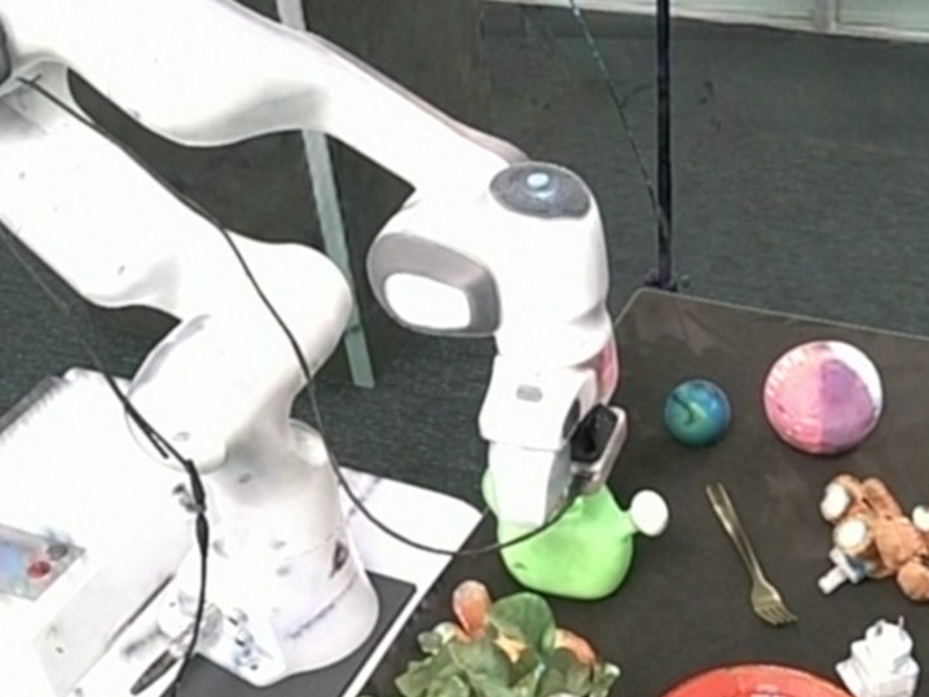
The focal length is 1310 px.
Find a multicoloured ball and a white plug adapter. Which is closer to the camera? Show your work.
Multicoloured ball: at (817, 395), depth: about 121.1 cm
White plug adapter: at (889, 647), depth: about 102.6 cm
Compare the depths: 102.6 < 121.1
Closer to the camera: white plug adapter
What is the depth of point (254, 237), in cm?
222.8
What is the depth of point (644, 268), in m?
2.598
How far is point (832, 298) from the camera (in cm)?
247.8
